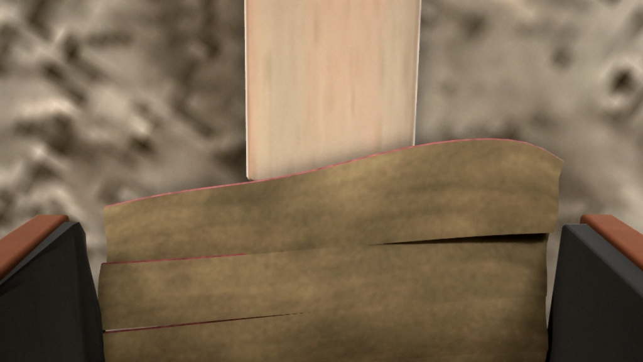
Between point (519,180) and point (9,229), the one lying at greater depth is point (9,229).
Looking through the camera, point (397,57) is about 8.0 cm away.
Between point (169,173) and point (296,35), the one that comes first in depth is point (296,35).
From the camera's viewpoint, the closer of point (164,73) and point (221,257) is point (221,257).
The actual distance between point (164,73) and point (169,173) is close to 1.9 cm.
